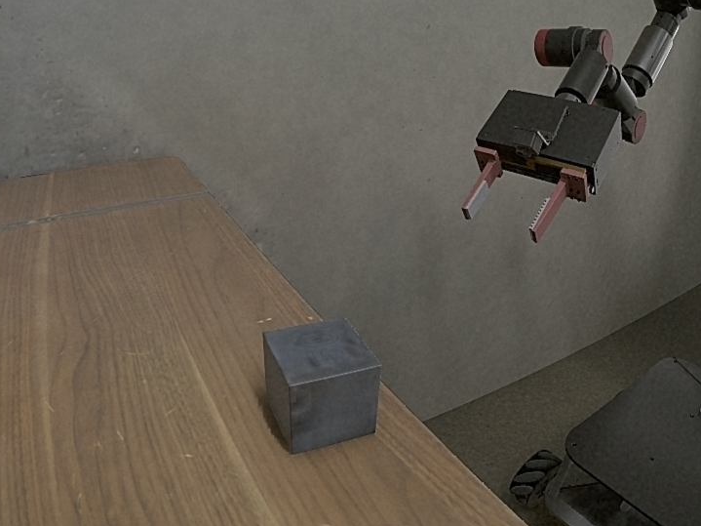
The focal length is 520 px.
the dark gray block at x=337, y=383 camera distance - 267mm
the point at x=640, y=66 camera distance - 789mm
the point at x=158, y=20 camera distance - 730mm
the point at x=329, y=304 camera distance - 1140mm
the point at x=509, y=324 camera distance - 1517mm
